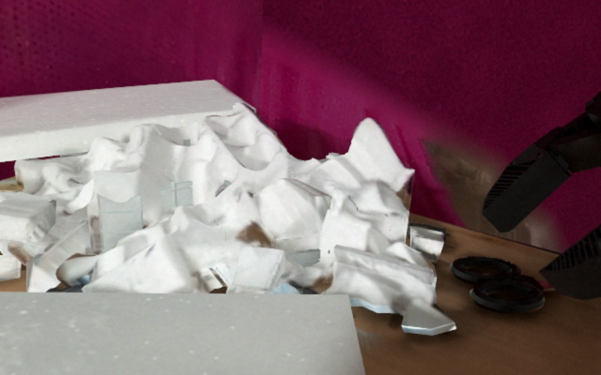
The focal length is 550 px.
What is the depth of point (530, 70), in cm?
117.1
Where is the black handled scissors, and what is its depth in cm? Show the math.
Pixel: (484, 283)
Edges: (452, 262), (539, 308)
Apparent span = √((539 − 452)² + (308 − 262)²) = 98 px
Physical span ≈ 6.3 cm
Depth = focal length × physical span / apparent span = 550 × 6.3 / 98 = 35.4 cm
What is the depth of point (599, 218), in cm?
140.7
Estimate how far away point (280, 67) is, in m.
0.997
